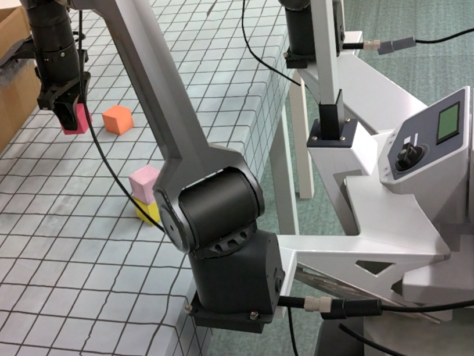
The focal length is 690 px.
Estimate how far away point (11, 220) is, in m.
1.023
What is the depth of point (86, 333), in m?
0.810
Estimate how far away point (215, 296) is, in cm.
72.8
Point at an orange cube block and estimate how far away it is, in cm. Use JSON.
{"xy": [115, 122], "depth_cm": 114.6}
